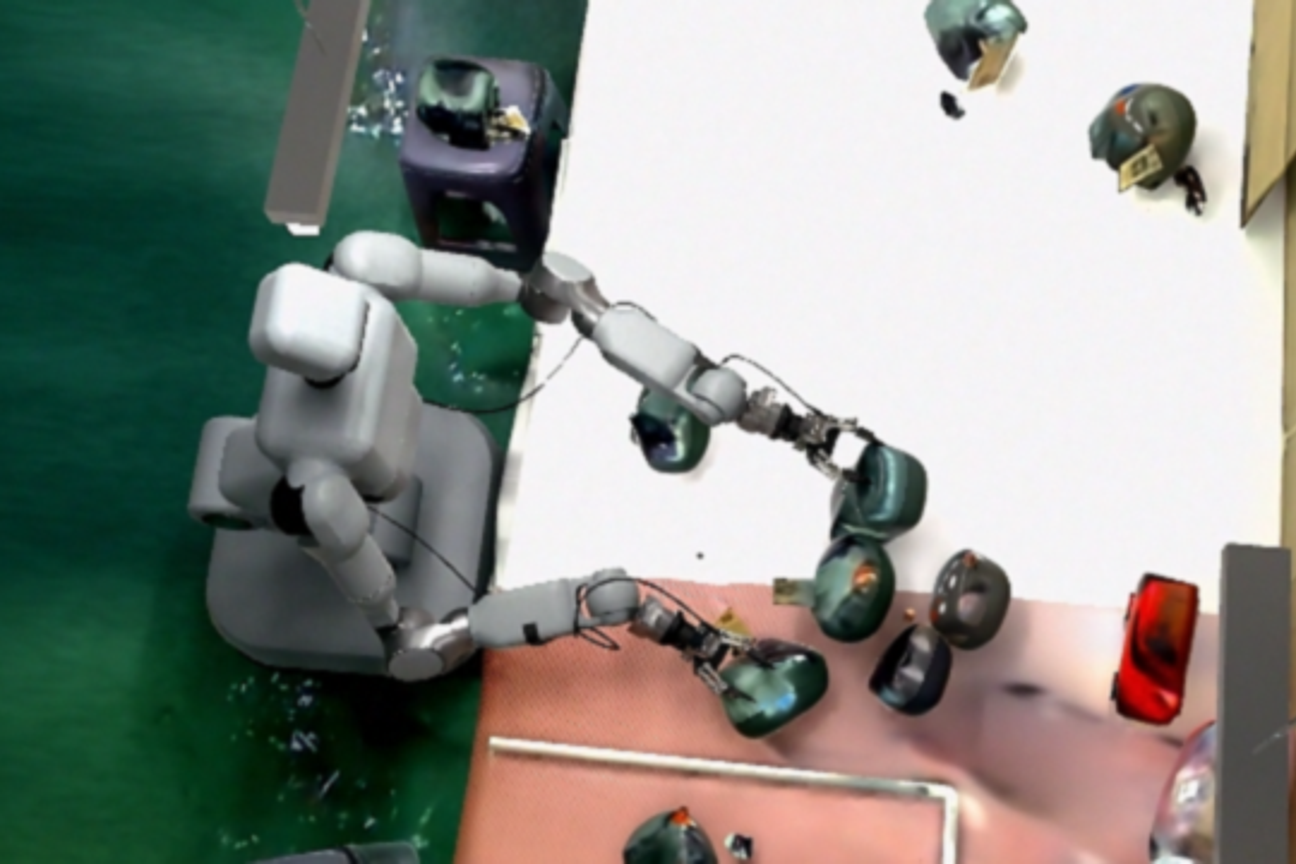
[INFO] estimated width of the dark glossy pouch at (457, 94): 0.18 metres
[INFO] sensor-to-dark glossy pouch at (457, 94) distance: 3.75 metres
